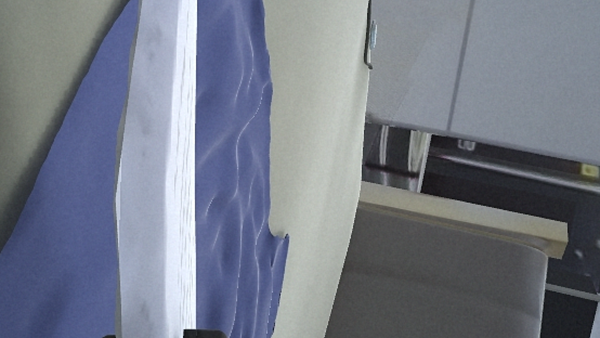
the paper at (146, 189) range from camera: 9.1 cm.
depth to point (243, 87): 60.2 cm.
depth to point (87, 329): 40.2 cm.
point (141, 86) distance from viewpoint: 9.4 cm.
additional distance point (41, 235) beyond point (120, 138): 25.2 cm.
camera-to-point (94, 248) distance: 40.0 cm.
